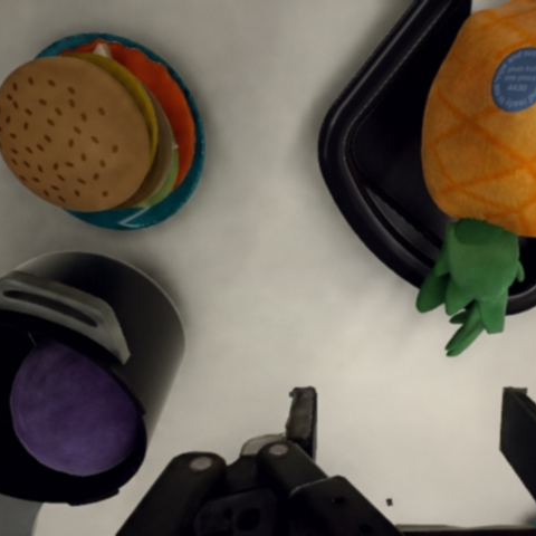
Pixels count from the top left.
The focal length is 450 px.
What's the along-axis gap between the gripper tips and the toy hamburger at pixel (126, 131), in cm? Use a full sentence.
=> Projected onto the approach axis, the distance from the fingertips to the toy hamburger at pixel (126, 131) comes to 3.5 centimeters.
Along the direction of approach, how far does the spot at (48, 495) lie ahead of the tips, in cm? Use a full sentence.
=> Only counting the approach direction, the spot at (48, 495) is forward of the fingertip plane by 5.8 centimeters.
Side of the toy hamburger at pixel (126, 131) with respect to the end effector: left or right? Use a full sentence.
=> From the hand's current position, the toy hamburger at pixel (126, 131) is to the left.
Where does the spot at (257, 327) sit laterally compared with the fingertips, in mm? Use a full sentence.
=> Measured sideways from the fingers, the position of the spot at (257, 327) is 74 millimeters to the left.
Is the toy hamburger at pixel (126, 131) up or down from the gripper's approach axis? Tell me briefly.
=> Move the gripper up.
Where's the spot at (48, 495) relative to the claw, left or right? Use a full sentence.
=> Compared with the jaws, the spot at (48, 495) is off to the left.
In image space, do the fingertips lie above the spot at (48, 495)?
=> Yes.
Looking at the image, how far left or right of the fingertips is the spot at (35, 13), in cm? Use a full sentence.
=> To line the gripper up with the spot at (35, 13), it needs to move 17.7 centimeters to the left.
